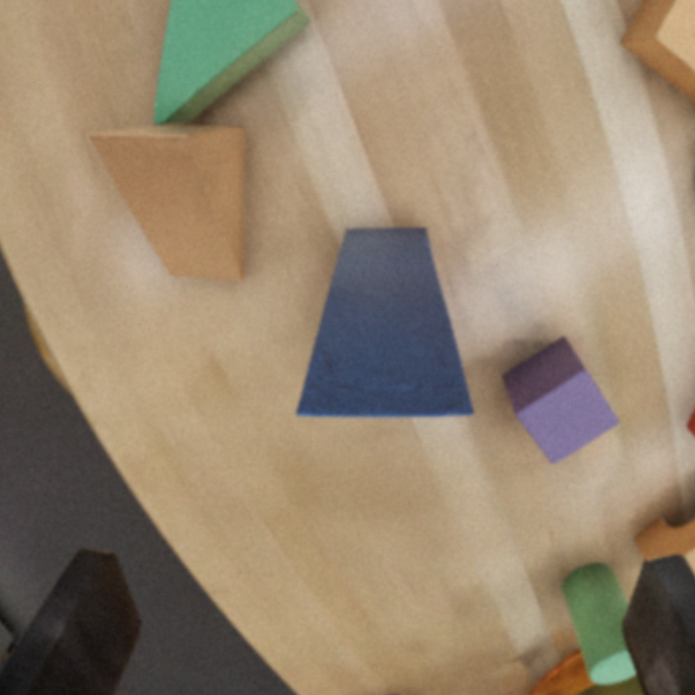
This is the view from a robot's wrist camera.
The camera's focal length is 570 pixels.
(1) How far is the purple block @ [567, 391] from me, looking through this camera? I need it in m.
Solution: Relative to the camera, the purple block @ [567, 391] sits at a depth of 0.238 m.
(2) How far into the scene is the tall blue triangle block @ [389, 348], counting from the camera? I need it in m.
Solution: Measured from the camera, the tall blue triangle block @ [389, 348] is 0.142 m away.
(3) Depth estimate for the spot at [181, 567], please. I need it in m.
Solution: The spot at [181, 567] lies at roughly 1.781 m from the camera.
(4) i need the depth for the spot at [301, 368]
I need it in m.
Solution: In this image, the depth of the spot at [301, 368] is roughly 0.284 m.
(5) What depth does the camera see the spot at [61, 277] at? I need it in m.
Solution: The estimated depth of the spot at [61, 277] from the camera is 0.276 m.
(6) Could you estimate how far the spot at [431, 124] is from the camera? I need it in m.
Solution: Measured from the camera, the spot at [431, 124] is 0.230 m away.
(7) How far apart, point to point, are the tall blue triangle block @ [389, 348] and the purple block @ [567, 391]? I need it in m.
Solution: The distance of the tall blue triangle block @ [389, 348] from the purple block @ [567, 391] is about 0.130 m.
(8) Work out how far the spot at [507, 553] is from the camera's viewpoint. I need it in m.
Solution: In camera coordinates, the spot at [507, 553] has a depth of 0.331 m.
